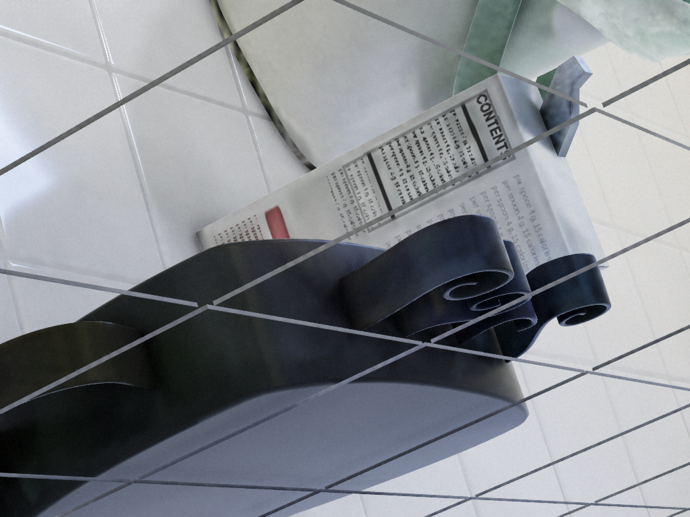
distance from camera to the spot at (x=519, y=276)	0.66 metres
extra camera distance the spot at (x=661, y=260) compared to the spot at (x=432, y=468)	0.42 metres
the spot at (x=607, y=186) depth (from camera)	1.46 metres
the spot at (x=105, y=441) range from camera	0.65 metres
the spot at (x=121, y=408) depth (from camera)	0.64 metres
